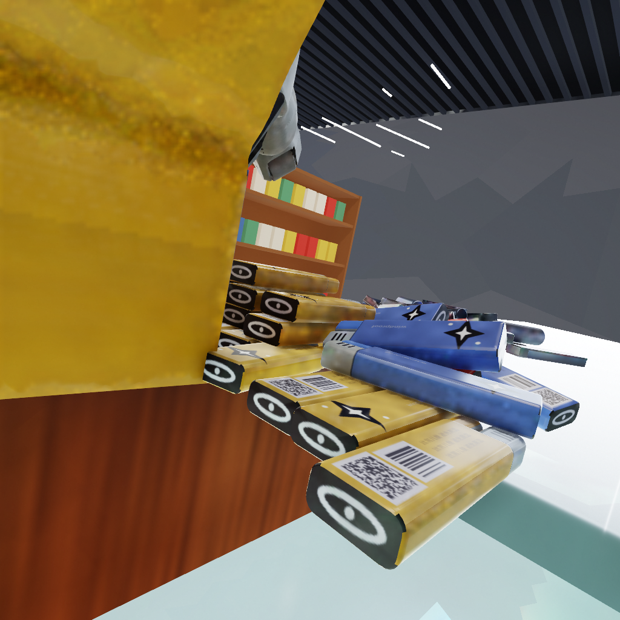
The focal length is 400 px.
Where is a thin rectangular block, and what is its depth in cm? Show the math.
Position in the image: (544, 353)
Opposite edges: (506, 348), (586, 362)
Size in the image = sqrt((586 - 506)^2 + (362 - 348)^2) = 81 px
Physical size ≈ 9.8 cm
Distance from the camera = focal length * physical size / size in the image = 400 * 9.8 / 81 = 48.4 cm
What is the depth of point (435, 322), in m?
0.19
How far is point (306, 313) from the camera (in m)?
0.20
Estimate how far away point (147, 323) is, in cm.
13.6
